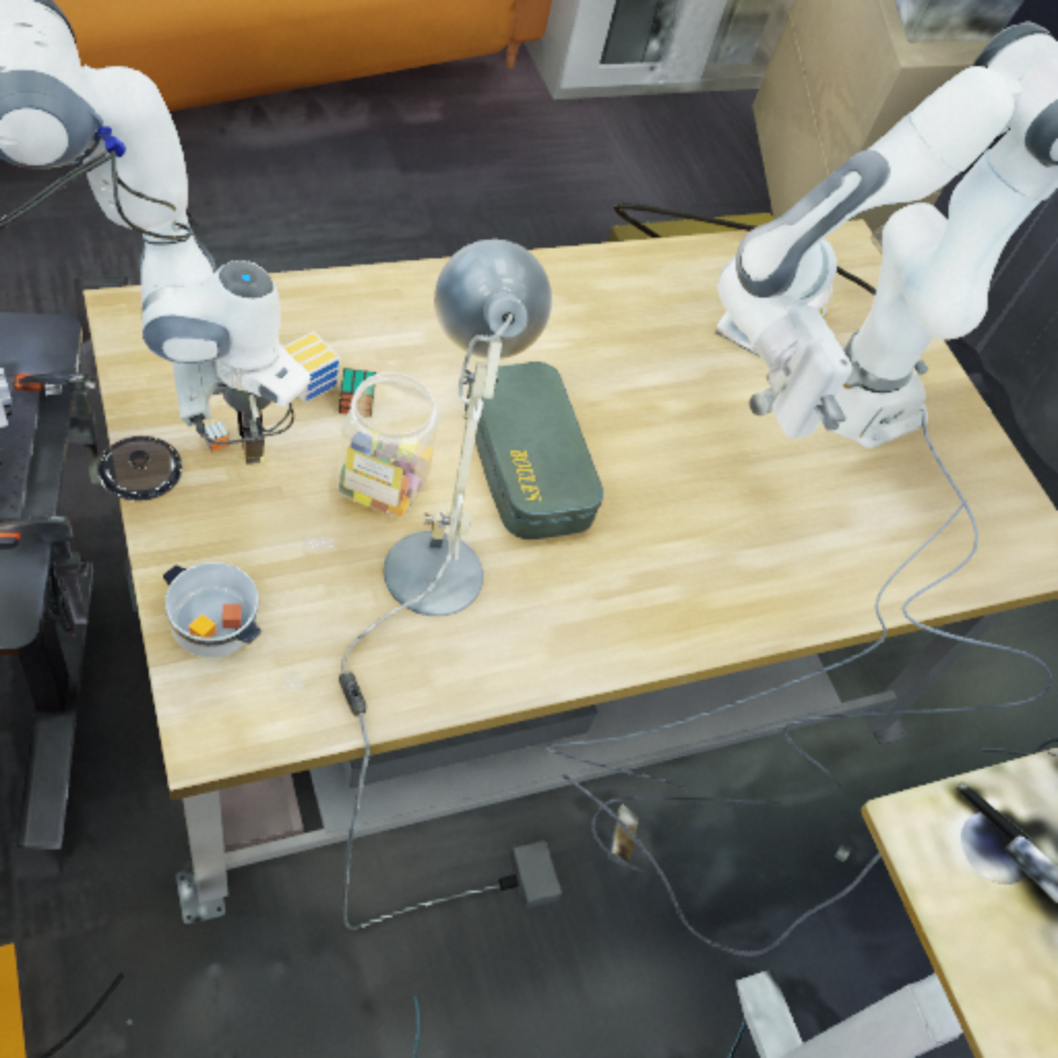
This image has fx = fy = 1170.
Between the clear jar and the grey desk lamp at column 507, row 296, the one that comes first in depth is the grey desk lamp.
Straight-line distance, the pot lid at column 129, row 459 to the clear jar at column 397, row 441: 0.4 m.
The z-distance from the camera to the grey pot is 1.7 m.
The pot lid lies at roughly 1.8 m from the camera.
